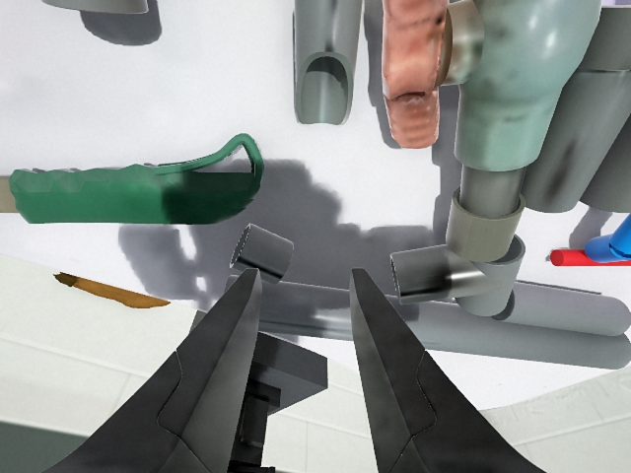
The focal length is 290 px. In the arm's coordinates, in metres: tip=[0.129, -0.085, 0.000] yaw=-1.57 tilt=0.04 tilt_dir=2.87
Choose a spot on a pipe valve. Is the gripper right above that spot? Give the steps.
Pipe valve: at (546, 41)
Spot straight below the gripper: (310, 169)
Error right in the picture ~ 0.070 m
Error up in the picture ~ 0.062 m
Picture right, in the arm's axes = (cos(yaw), sin(yaw)) = (cos(-1.57), sin(-1.57)) = (0.001, -1.000)
Picture up, in the arm's axes = (-sin(yaw), cos(yaw)) = (1.000, 0.001)
Move = error right * picture right + error up * picture up = 0.070 * (0.001, -1.000) + 0.062 * (1.000, 0.001) = (0.062, -0.070) m
Goal = tip + move = (0.129, -0.085) + (0.062, -0.070) = (0.191, -0.155) m
Distance to move = sqrt(0.062**2 + (-0.070)**2) = 0.094 m
Lined up (within 0.02 m)? 0.094 >= 0.02, so no
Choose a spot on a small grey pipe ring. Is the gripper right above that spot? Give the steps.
Small grey pipe ring: at (269, 253)
Spot straight below the gripper: (310, 169)
Error right in the picture ~ -0.023 m
Error up in the picture ~ -0.040 m
Picture right, in the arm's axes = (cos(yaw), sin(yaw)) = (cos(-1.57), sin(-1.57)) = (0.001, -1.000)
Picture up, in the arm's axes = (-sin(yaw), cos(yaw)) = (1.000, 0.001)
Move = error right * picture right + error up * picture up = -0.023 * (0.001, -1.000) + (-0.040) * (1.000, 0.001) = (-0.040, 0.023) m
Goal = tip + move = (0.129, -0.085) + (-0.040, 0.023) = (0.089, -0.062) m
Distance to move = sqrt((-0.040)**2 + 0.023**2) = 0.046 m
Lined up (within 0.02 m)? 0.046 >= 0.02, so no
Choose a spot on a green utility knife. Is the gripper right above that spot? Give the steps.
Green utility knife: at (152, 185)
Spot straight below the gripper: (310, 169)
Error right in the picture ~ -0.076 m
Error up in the picture ~ 0.001 m
Picture right, in the arm's axes = (cos(yaw), sin(yaw)) = (cos(-1.57), sin(-1.57)) = (0.001, -1.000)
Picture up, in the arm's axes = (-sin(yaw), cos(yaw)) = (1.000, 0.001)
Move = error right * picture right + error up * picture up = -0.076 * (0.001, -1.000) + 0.001 * (1.000, 0.001) = (0.001, 0.076) m
Goal = tip + move = (0.129, -0.085) + (0.001, 0.076) = (0.130, -0.009) m
Distance to move = sqrt(0.001**2 + 0.076**2) = 0.076 m
Lined up (within 0.02 m)? 0.076 >= 0.02, so no
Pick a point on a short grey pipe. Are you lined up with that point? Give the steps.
Short grey pipe: at (586, 311)
Spot straight below the gripper: (310, 169)
Error right in the picture ~ 0.185 m
Error up in the picture ~ -0.092 m
Picture right, in the arm's axes = (cos(yaw), sin(yaw)) = (cos(-1.57), sin(-1.57)) = (0.001, -1.000)
Picture up, in the arm's axes = (-sin(yaw), cos(yaw)) = (1.000, 0.001)
Move = error right * picture right + error up * picture up = 0.185 * (0.001, -1.000) + (-0.092) * (1.000, 0.001) = (-0.092, -0.185) m
Goal = tip + move = (0.129, -0.085) + (-0.092, -0.185) = (0.037, -0.270) m
Distance to move = sqrt((-0.092)**2 + (-0.185)**2) = 0.207 m
Lined up (within 0.02 m)? 0.207 >= 0.02, so no
